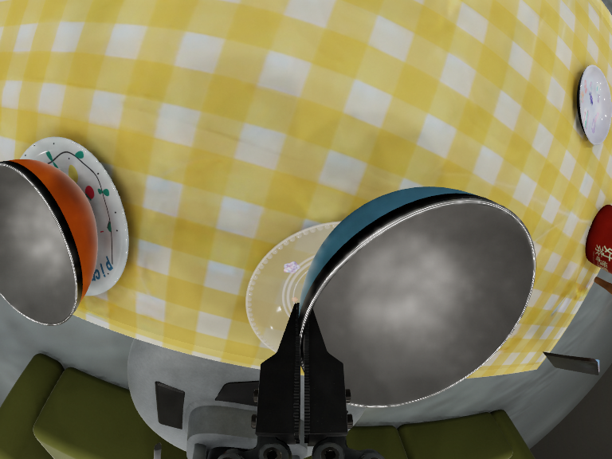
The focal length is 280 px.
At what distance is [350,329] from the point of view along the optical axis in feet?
0.533

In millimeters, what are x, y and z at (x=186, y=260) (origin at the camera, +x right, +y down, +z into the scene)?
(-94, 24, 210)

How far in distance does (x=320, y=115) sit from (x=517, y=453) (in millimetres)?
1806

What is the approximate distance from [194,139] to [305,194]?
0.087m

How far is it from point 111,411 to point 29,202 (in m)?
0.901

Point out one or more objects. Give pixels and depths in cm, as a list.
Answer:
- thin black slab (555, 360): 26.2 cm
- small white patterned plate (589, 91): 17.9 cm
- blue steel bowl (413, 270): 17.1 cm

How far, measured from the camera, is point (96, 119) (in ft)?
0.523

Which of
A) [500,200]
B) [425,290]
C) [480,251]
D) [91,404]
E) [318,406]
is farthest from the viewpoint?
[91,404]

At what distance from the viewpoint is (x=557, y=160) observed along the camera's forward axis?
21.0 cm

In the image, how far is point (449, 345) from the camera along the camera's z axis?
0.501 ft

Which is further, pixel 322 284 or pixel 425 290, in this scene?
pixel 425 290

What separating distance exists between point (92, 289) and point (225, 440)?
1.239 ft

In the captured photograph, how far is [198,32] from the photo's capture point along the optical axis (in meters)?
0.149

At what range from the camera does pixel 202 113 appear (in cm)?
17.1

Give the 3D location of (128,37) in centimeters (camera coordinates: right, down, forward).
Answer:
(-12.5, -13.6, 14.1)

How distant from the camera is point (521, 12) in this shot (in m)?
0.151

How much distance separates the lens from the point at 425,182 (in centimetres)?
20.7

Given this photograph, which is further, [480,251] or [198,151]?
[198,151]
